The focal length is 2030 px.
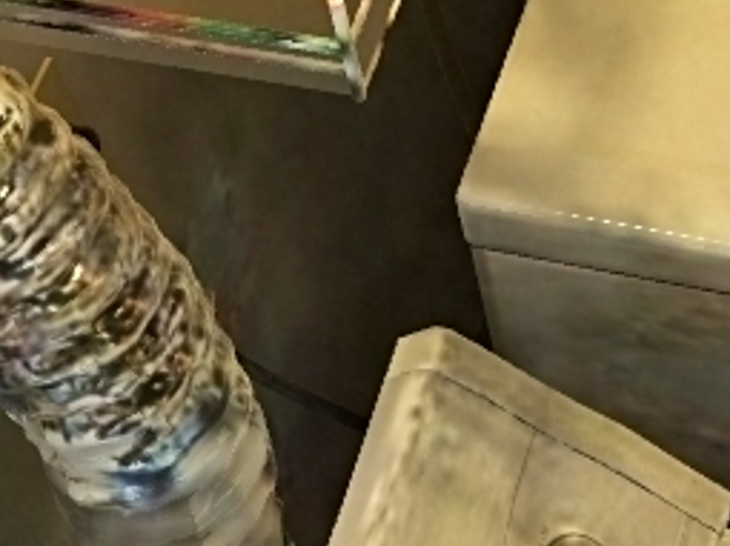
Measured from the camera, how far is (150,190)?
1282mm

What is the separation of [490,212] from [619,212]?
0.207 feet

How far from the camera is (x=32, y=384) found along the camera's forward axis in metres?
0.853

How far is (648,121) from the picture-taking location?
99.5 cm

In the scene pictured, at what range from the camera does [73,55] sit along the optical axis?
1.151 m

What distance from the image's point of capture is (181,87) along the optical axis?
1301mm

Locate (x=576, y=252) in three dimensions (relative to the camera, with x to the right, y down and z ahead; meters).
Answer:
(0.103, -0.010, 0.987)

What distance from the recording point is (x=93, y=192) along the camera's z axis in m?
0.834

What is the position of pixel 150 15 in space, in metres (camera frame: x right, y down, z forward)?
(-0.074, -0.089, 0.710)

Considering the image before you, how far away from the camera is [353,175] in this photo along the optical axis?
1.659 m

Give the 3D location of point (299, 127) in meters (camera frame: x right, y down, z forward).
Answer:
(-0.048, -0.108, 1.518)

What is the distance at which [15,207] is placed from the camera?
0.807m

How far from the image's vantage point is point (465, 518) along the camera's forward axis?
83.3 centimetres

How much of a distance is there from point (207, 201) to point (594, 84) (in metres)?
0.425

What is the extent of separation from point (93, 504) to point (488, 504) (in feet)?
0.609
